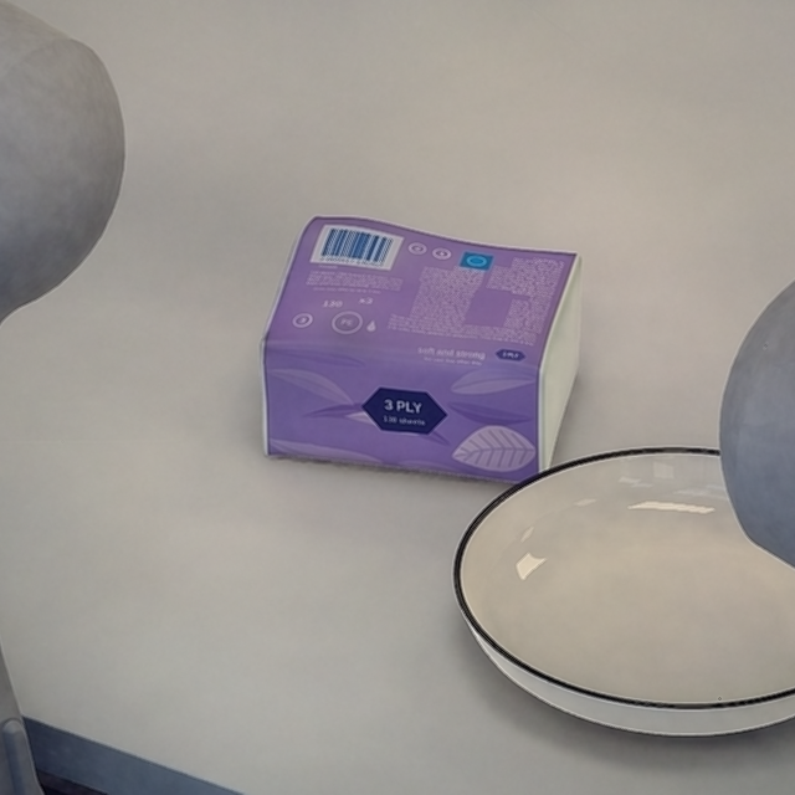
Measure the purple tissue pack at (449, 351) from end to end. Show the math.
Physical size ~ 14.5 cm
Edge pixels: (263, 330), (578, 366)
Apparent size = sqrt((578 - 263)**2 + (366 - 330)**2) = 317 px
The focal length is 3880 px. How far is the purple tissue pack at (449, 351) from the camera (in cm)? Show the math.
Depth = focal length * physical size / apparent size = 3880 * 14.5 / 317 = 177.5 cm
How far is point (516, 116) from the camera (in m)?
1.955
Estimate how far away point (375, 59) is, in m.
2.007
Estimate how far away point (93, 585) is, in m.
1.610
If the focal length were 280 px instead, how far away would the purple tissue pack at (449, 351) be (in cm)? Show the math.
Depth = focal length * physical size / apparent size = 280 * 14.5 / 317 = 12.8 cm
